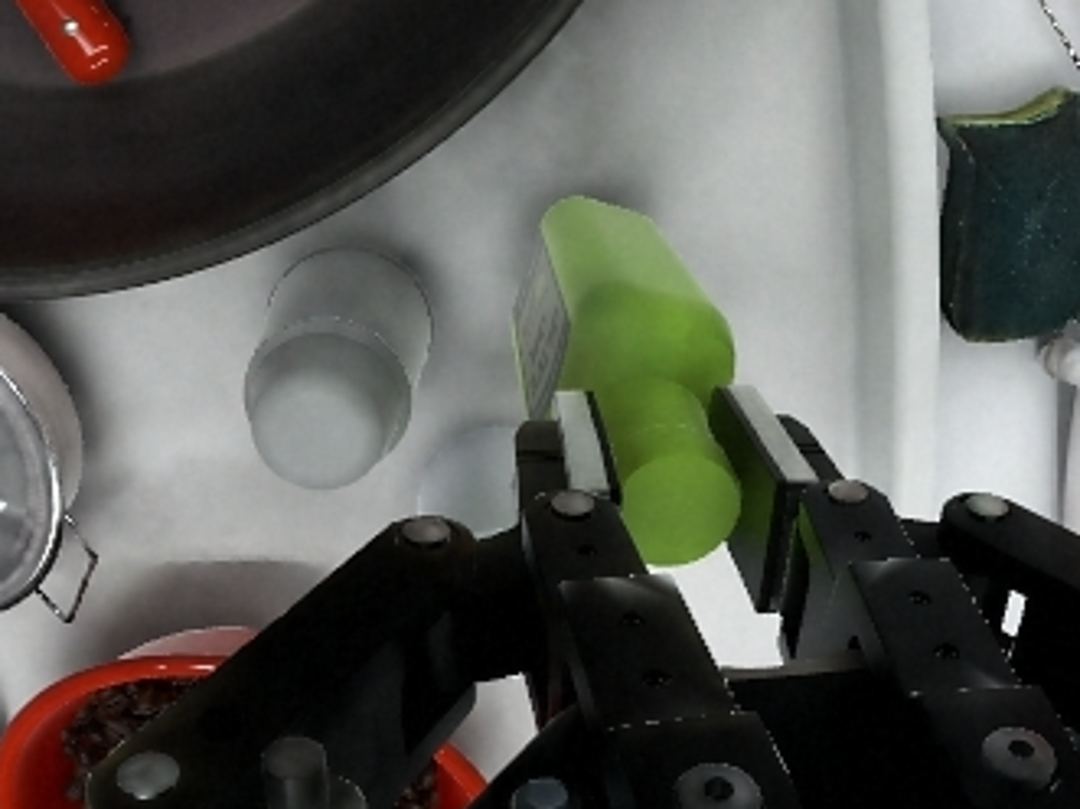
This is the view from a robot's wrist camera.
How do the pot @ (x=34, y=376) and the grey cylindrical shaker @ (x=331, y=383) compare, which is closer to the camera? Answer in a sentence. Between the grey cylindrical shaker @ (x=331, y=383) and the pot @ (x=34, y=376), the nearer to the camera turns out to be the grey cylindrical shaker.
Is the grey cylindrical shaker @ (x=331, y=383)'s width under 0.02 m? No.
